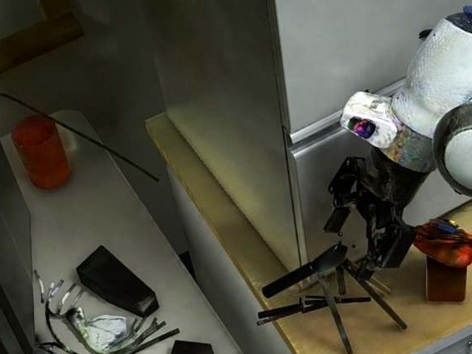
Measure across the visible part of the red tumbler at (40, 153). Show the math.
Real size ≈ 14.2 cm
Endpoints: (28, 116), (53, 188)
Size in the image = √((53 − 28)² + (188 − 116)²) = 76 px
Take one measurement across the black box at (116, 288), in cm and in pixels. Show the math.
Real size ≈ 7.2 cm
Endpoints: (105, 301), (132, 272)
Size in the image = √((132 − 105)² + (301 − 272)²) = 40 px
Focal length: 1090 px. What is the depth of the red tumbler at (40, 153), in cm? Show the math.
Depth = focal length × real size / size in the image = 1090 × 14.2 / 76 = 203.7 cm
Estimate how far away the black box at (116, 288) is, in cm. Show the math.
Depth = focal length × real size / size in the image = 1090 × 7.2 / 40 = 196.2 cm
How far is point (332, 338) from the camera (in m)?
1.570
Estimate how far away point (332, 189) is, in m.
1.385
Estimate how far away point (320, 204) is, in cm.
146.6
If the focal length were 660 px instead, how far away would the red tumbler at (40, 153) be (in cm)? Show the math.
Depth = focal length × real size / size in the image = 660 × 14.2 / 76 = 123.3 cm
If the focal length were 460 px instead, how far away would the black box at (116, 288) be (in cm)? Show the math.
Depth = focal length × real size / size in the image = 460 × 7.2 / 40 = 82.8 cm
